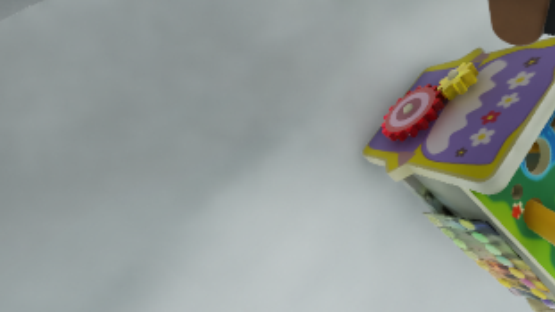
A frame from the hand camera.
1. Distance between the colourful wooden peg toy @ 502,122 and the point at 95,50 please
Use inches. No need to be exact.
11 inches
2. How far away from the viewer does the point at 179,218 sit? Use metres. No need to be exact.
0.23 metres
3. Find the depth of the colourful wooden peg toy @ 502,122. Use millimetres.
140 millimetres
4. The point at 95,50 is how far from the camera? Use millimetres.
205 millimetres
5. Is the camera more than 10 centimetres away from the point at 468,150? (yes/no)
yes
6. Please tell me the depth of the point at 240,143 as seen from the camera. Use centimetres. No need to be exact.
23 centimetres
